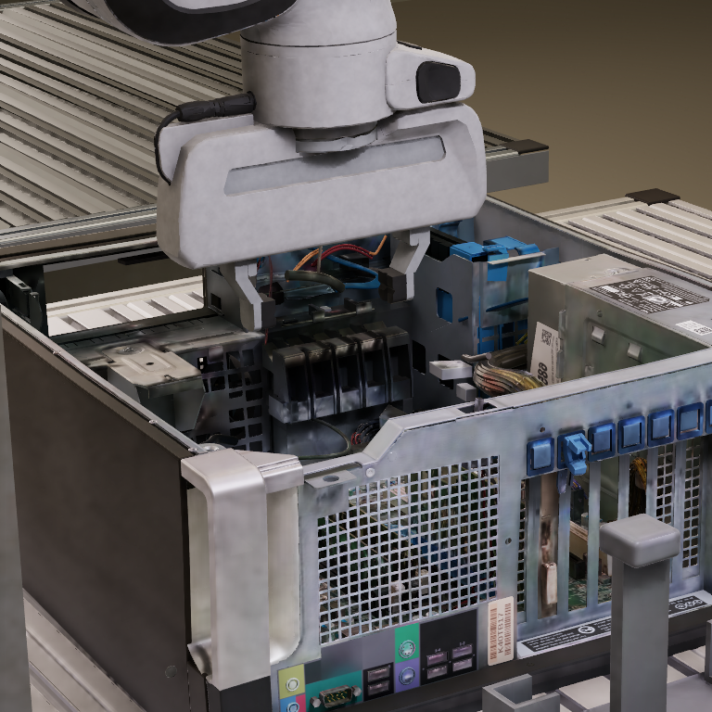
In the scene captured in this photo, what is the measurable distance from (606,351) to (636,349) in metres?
0.034

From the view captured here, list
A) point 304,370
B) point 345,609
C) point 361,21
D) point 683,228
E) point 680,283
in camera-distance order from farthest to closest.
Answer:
1. point 683,228
2. point 304,370
3. point 680,283
4. point 345,609
5. point 361,21

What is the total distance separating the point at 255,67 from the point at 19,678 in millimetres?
1207

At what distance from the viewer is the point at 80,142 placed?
2536mm

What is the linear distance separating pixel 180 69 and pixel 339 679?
5.832 feet

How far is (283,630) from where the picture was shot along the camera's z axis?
1.196 meters

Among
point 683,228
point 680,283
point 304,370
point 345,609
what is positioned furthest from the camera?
point 683,228

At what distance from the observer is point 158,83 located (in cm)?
281.3

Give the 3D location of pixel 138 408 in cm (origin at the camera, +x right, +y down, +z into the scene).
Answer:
(-11.9, 2.9, 123.5)

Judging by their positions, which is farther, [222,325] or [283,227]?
[222,325]

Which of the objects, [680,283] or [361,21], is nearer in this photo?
[361,21]

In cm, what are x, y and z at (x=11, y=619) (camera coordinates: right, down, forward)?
(-0.9, 0.7, 6.2)

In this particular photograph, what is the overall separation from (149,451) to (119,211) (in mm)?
1085

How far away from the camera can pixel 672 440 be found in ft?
4.208

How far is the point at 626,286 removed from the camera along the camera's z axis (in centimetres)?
142.8

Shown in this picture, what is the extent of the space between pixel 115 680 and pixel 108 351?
12.09 inches

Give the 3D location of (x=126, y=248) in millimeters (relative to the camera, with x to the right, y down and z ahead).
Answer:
(-156, -73, 1538)

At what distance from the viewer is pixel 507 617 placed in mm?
1262

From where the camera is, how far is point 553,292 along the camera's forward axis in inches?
57.42

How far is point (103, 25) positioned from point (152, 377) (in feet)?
5.939

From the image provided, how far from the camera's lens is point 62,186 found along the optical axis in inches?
93.22

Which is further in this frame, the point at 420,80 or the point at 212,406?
the point at 212,406

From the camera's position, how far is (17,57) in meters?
2.996
